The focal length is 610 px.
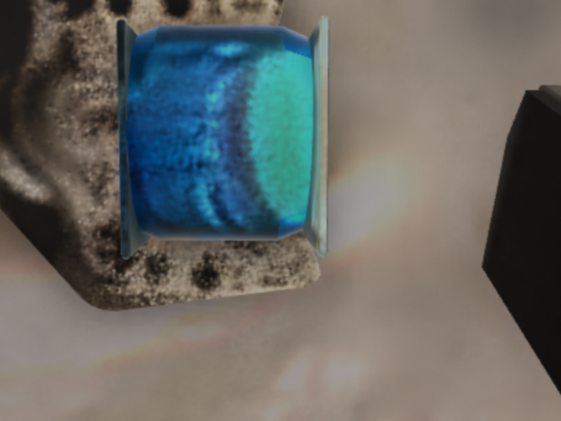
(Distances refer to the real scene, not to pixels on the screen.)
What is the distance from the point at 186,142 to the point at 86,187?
0.035m

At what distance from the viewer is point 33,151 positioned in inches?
4.30

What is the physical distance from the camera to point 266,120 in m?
0.085

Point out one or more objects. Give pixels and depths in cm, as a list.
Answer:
- small motor [149, 195]: 8.7 cm

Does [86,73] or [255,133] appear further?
[86,73]

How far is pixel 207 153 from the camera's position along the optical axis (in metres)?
0.085

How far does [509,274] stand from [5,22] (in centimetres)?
9.1

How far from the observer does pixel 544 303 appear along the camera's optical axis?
6.7 centimetres

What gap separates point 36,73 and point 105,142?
0.017m

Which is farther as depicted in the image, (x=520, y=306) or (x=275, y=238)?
(x=275, y=238)

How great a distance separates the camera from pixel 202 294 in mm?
116

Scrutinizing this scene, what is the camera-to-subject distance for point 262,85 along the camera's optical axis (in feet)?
0.281

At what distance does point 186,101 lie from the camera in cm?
8.4

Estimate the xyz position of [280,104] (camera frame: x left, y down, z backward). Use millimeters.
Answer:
(0, -15, -85)

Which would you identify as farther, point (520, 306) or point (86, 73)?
point (86, 73)

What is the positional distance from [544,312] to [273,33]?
5.3 centimetres

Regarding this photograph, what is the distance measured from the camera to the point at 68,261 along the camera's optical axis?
0.113 meters

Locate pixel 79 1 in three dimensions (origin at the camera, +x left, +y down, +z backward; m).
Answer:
(0.035, -0.037, -0.106)
